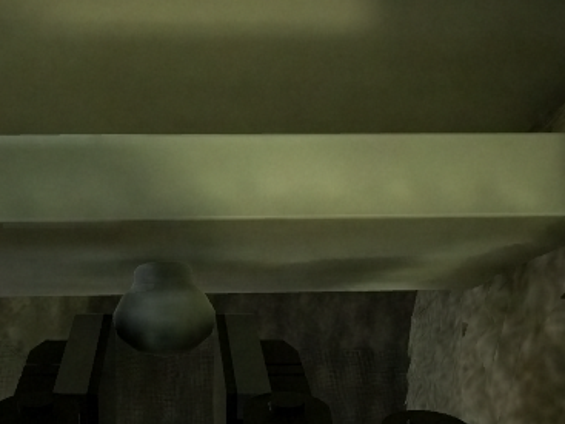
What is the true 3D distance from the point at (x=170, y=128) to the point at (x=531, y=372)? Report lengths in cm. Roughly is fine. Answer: 9 centimeters
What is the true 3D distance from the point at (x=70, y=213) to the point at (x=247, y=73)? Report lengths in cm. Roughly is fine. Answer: 9 centimeters
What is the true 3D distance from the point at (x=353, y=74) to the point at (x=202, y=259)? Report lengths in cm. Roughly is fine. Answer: 7 centimeters
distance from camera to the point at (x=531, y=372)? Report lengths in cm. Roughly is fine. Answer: 19 centimeters
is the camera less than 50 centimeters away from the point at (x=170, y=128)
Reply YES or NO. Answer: YES
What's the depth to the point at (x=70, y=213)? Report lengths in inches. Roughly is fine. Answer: 6 inches
